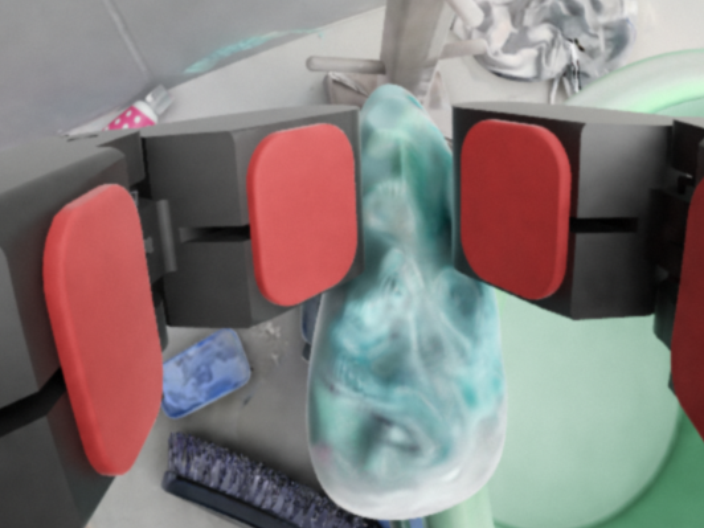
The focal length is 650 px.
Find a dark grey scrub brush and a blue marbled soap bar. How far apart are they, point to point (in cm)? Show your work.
Dark grey scrub brush: pixel (224, 490), depth ≈ 42.5 cm
Blue marbled soap bar: pixel (195, 371), depth ≈ 45.2 cm
Offset across the image ≈ 8.4 cm
Depth offset = 45.2 - 42.5 = 2.7 cm
Straight-line distance = √(offset across the image² + depth offset²) = √(8.4² + 2.7²) = 8.8 cm
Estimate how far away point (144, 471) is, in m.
0.462
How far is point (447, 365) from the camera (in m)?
0.150
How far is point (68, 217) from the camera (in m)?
0.063
